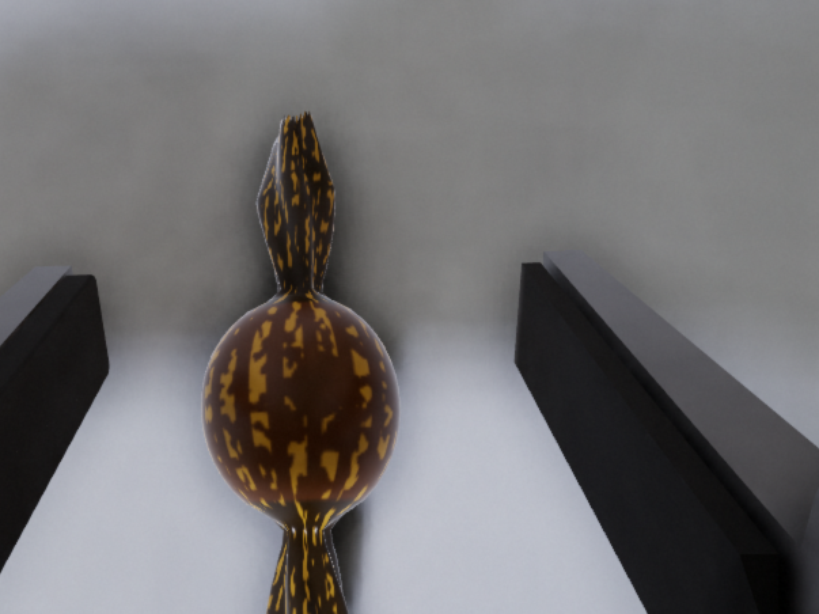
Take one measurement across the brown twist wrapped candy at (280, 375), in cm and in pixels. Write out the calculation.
Actual size ~ 2.2 cm
Opposite edges: (201, 402), (381, 343)
Apparent size = sqrt((381 - 201)**2 + (402 - 343)**2) = 189 px
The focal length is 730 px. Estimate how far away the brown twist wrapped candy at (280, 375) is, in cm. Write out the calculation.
Distance from the camera = focal length * actual size / apparent size = 730 * 2.2 / 189 = 8.5 cm
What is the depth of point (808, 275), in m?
0.11
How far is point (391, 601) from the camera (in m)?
0.10
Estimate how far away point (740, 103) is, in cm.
11.5
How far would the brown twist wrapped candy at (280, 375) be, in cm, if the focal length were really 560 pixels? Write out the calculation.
Distance from the camera = focal length * actual size / apparent size = 560 * 2.2 / 189 = 6.5 cm
